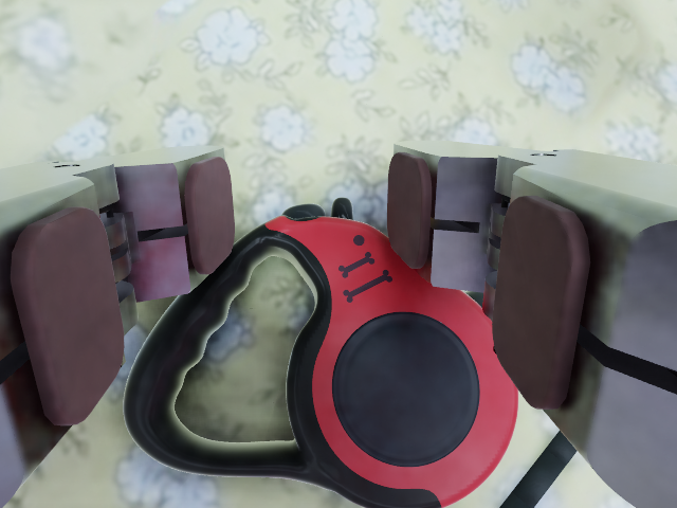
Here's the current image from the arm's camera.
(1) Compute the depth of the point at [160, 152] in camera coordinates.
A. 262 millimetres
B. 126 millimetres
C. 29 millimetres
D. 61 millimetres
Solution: B
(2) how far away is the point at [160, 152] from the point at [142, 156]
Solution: 8 millimetres
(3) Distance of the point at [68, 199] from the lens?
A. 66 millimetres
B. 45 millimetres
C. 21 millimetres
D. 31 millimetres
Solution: A
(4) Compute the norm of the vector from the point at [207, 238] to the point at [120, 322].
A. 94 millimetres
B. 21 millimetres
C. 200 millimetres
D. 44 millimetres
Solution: D
